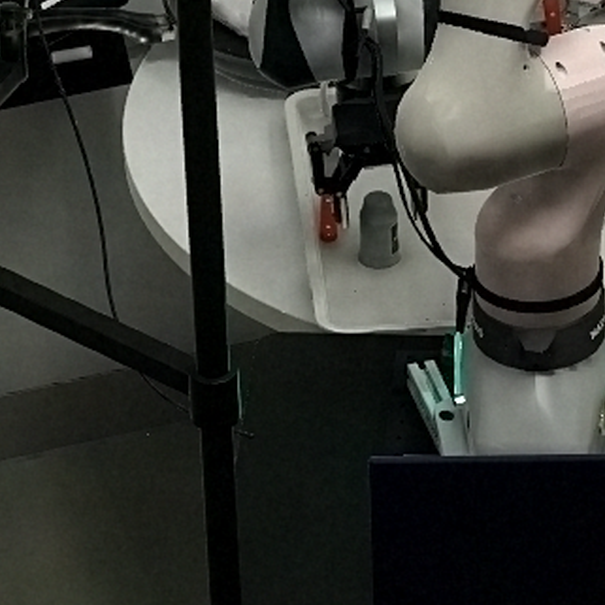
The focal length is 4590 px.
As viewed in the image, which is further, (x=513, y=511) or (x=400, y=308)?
(x=400, y=308)

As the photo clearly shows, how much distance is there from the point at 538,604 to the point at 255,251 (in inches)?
38.99

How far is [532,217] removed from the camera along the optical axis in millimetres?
3971

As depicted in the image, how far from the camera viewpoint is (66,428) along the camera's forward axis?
5.489m

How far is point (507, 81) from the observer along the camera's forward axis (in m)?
3.867

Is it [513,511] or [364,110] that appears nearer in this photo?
[513,511]

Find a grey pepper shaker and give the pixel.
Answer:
(374,240)

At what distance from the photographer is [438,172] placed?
12.722 feet

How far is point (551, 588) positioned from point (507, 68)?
486mm

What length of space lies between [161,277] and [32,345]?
0.171 metres

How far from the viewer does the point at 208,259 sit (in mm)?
3682

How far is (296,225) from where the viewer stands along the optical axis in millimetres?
4591

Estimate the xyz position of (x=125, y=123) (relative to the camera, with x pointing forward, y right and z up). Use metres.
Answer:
(4.759, -0.184, 0.186)

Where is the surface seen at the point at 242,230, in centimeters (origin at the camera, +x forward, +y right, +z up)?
(458.6, -6.0, 7.2)

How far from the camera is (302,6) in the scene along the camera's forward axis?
4207 mm

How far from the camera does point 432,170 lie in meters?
3.879

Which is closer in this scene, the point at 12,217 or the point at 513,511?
the point at 513,511

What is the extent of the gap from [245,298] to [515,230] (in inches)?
22.93
